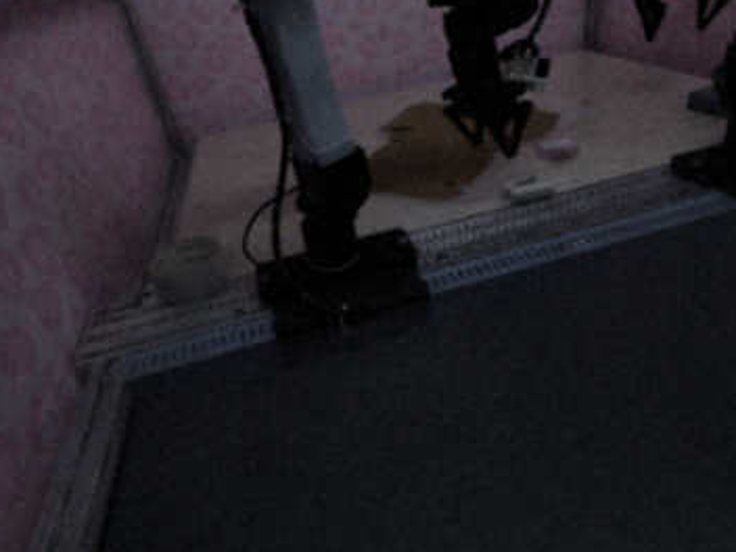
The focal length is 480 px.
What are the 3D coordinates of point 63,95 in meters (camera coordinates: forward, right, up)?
(0.687, -0.459, 0.279)

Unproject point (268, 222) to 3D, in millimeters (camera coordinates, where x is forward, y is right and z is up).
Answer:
(766, -159, 94)

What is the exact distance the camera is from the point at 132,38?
1.04 metres

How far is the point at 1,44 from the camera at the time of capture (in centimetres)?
54.4

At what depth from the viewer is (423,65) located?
1268 millimetres

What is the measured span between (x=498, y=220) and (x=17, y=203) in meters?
0.59

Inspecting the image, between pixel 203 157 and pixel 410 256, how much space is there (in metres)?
0.68

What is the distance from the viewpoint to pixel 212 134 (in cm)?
119.9

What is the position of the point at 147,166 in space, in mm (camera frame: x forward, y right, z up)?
(1013, -478, 248)

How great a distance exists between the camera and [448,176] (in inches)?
31.03

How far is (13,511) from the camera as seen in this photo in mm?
433

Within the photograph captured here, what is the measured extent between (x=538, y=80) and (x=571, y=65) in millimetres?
685

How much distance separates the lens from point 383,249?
24.16 inches

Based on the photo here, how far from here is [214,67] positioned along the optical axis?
115.0cm

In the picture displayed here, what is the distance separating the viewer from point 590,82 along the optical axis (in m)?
1.07

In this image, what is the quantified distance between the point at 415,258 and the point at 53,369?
0.42 m

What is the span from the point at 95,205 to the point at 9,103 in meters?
0.20
